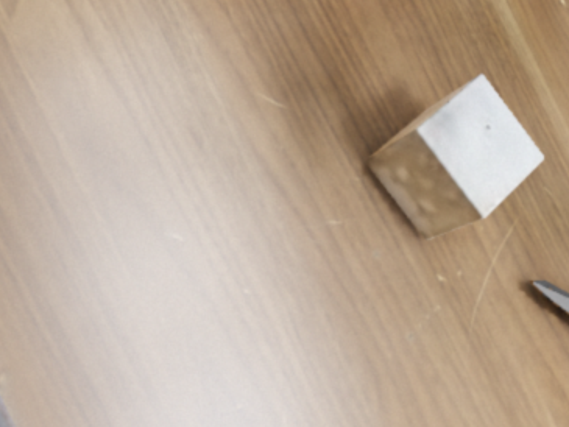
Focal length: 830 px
Operator: What's the range from the camera to the block at x=479, y=162? Tell me briefly.
Robot: About 393 millimetres.
Operator: Is the spot at pixel x=435, y=30 less than 210 millimetres out from the lens? Yes or no?
Robot: No.
Operator: For the log: distance between the block at x=479, y=162 and the spot at pixel x=435, y=30? Tell me briefly.
Robot: Around 112 millimetres.
Operator: From the camera, how far is the spot at pixel x=155, y=66? Tell me briefly.
Robot: Maybe 400 millimetres.
Operator: What's the z-distance of the spot at pixel x=311, y=70 from the camera? Tell me briefly.
Robot: Roughly 433 millimetres.
Operator: Camera-to-spot at pixel x=560, y=77 range? Tell me briefly.
Robot: Depth: 500 millimetres.
